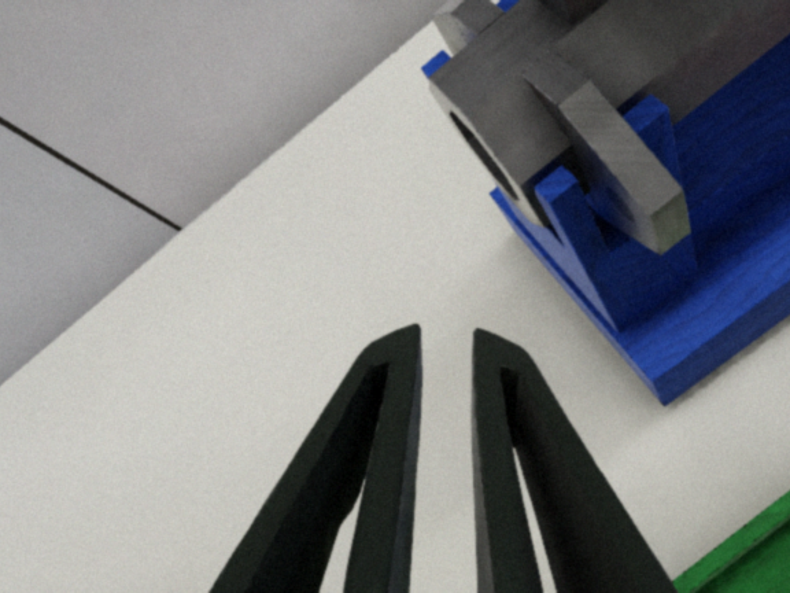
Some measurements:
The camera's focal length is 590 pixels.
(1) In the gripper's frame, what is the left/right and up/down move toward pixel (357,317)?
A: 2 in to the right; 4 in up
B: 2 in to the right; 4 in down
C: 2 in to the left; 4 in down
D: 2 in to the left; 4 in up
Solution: C
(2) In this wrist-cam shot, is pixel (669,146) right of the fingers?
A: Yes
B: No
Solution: A
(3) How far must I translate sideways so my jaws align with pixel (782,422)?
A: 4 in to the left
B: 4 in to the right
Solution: B
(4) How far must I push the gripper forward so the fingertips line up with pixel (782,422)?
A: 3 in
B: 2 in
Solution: A
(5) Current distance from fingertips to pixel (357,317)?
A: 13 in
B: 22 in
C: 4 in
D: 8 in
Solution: D
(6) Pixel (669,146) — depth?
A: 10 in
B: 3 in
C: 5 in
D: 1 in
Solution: C
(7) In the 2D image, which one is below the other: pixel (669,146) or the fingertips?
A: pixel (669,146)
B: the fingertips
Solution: B
